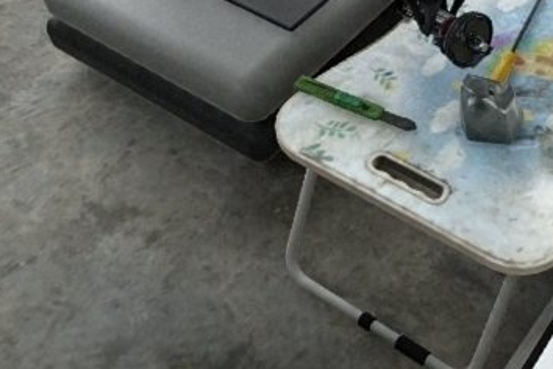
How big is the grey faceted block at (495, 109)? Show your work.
Real size ~ 8.3 cm
Endpoints: (459, 106), (524, 113)
Size in pixels = sqrt((524 - 459)**2 + (113 - 106)**2) = 65 px
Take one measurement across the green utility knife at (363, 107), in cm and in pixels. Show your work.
Real size ~ 17.3 cm
Endpoints: (296, 81), (417, 129)
Size in pixels = sqrt((417 - 296)**2 + (129 - 81)**2) = 130 px
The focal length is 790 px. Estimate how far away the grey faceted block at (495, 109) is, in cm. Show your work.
Depth = focal length * real size / size in pixels = 790 * 8.3 / 65 = 100.9 cm
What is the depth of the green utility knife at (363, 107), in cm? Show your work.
Depth = focal length * real size / size in pixels = 790 * 17.3 / 130 = 105.1 cm
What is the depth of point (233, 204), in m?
1.203
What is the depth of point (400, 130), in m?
0.972
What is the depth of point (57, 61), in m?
1.413
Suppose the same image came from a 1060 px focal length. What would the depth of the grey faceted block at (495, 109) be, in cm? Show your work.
Depth = focal length * real size / size in pixels = 1060 * 8.3 / 65 = 135.4 cm
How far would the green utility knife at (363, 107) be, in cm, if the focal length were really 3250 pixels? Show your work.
Depth = focal length * real size / size in pixels = 3250 * 17.3 / 130 = 432.5 cm
